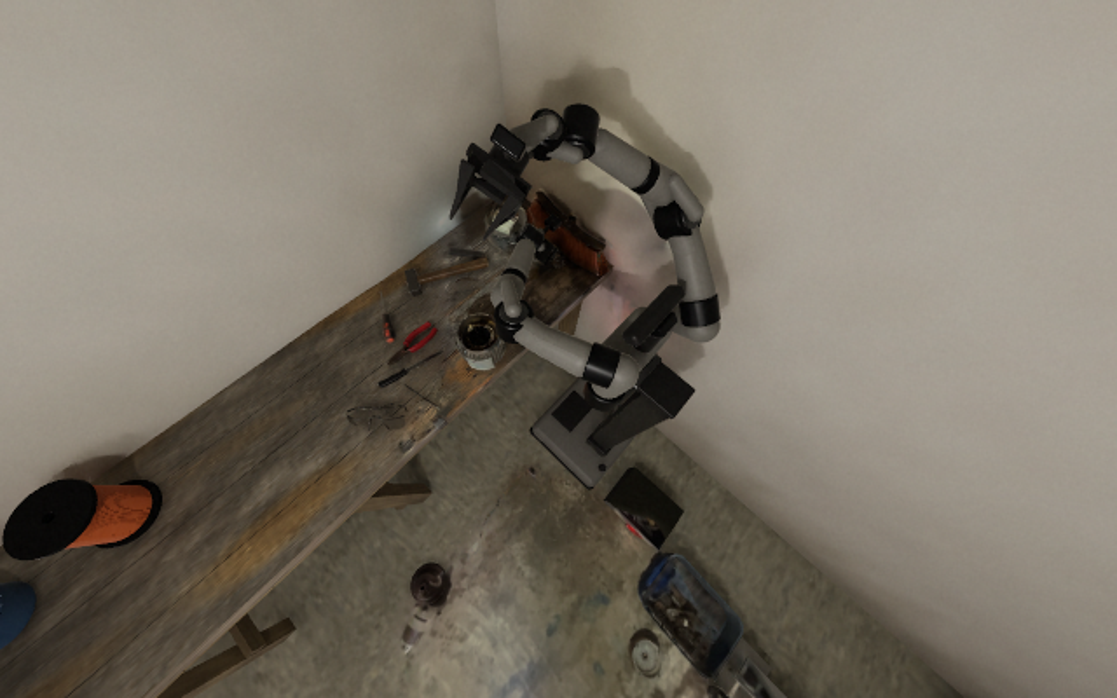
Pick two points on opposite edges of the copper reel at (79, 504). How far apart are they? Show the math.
Actual size ~ 15.8 cm
Edges: (76, 478), (86, 545)
Apparent size = sqrt((86 - 76)**2 + (545 - 478)**2) = 68 px
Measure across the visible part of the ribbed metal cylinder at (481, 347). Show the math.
Actual size ~ 17.4 cm
Edges: (467, 315), (490, 367)
Apparent size = sqrt((490 - 467)**2 + (367 - 315)**2) = 57 px
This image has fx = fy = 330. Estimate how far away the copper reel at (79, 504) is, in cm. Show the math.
Depth = focal length * actual size / apparent size = 330 * 15.8 / 68 = 76.7 cm
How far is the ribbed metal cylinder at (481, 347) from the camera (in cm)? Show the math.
Depth = focal length * actual size / apparent size = 330 * 17.4 / 57 = 100.7 cm
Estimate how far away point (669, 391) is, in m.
0.895
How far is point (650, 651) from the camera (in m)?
1.627
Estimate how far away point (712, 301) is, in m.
0.745
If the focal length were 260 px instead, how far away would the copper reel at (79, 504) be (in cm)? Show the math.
Depth = focal length * actual size / apparent size = 260 * 15.8 / 68 = 60.4 cm
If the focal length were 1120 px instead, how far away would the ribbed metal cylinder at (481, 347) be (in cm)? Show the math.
Depth = focal length * actual size / apparent size = 1120 * 17.4 / 57 = 341.9 cm
